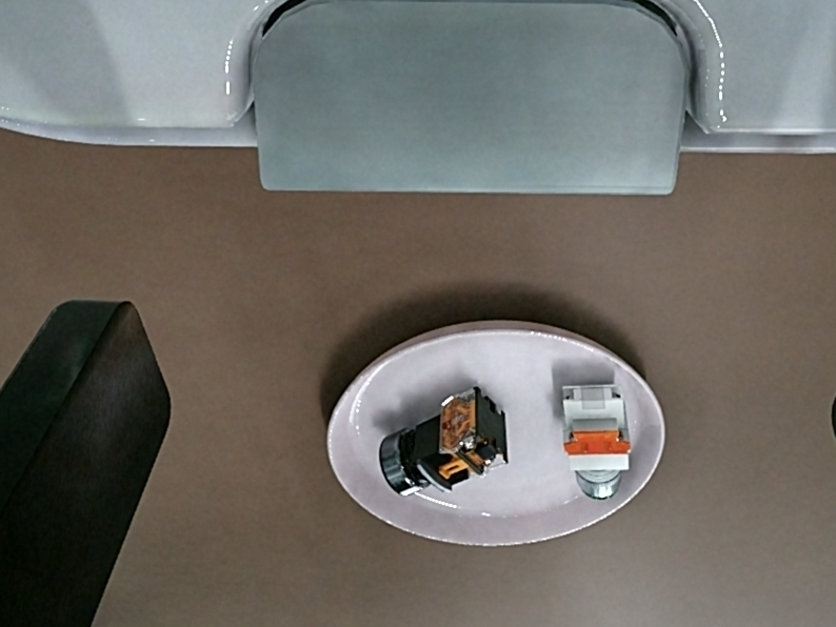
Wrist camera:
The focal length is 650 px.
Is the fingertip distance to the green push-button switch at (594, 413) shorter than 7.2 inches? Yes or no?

No

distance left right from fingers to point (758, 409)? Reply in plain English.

About 6.7 inches right.

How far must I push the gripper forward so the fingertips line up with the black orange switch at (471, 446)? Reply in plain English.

Around 5.1 inches forward.

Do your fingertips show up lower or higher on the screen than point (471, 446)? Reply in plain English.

The fingertips are higher in the photo.

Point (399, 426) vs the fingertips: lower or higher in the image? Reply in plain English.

Point (399, 426) is lower in the image.

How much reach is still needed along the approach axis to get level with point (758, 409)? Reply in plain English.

Point (758, 409) is 6.5 inches ahead.

